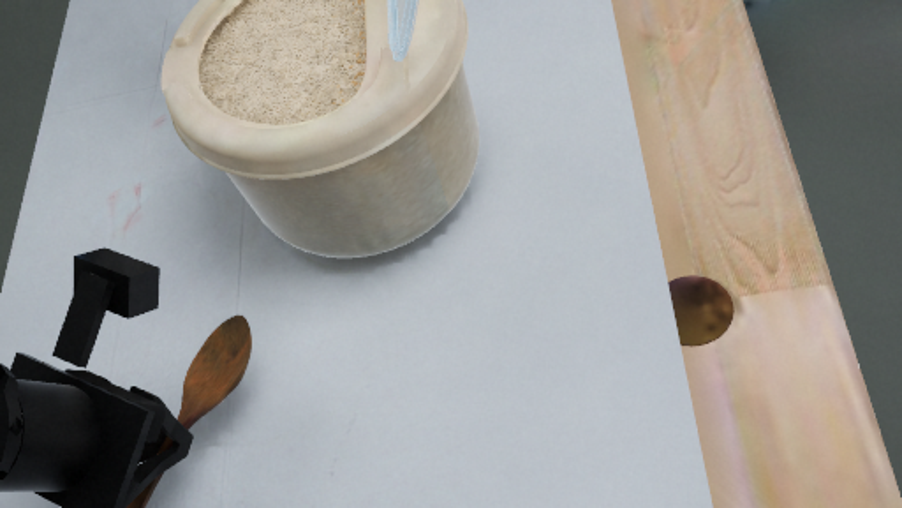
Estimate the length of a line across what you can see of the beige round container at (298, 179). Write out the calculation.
Physical size: about 20.3 cm
Edge pixels: (174, 128), (478, 128)
Size in the image = 478 - 174 = 304 px
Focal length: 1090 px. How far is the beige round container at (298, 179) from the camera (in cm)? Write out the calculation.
Distance from the camera = focal length * physical size / size in the image = 1090 * 20.3 / 304 = 72.8 cm
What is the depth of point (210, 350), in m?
0.71
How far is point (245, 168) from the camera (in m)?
0.66
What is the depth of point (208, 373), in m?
0.70
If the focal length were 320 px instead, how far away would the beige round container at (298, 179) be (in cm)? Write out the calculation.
Distance from the camera = focal length * physical size / size in the image = 320 * 20.3 / 304 = 21.4 cm
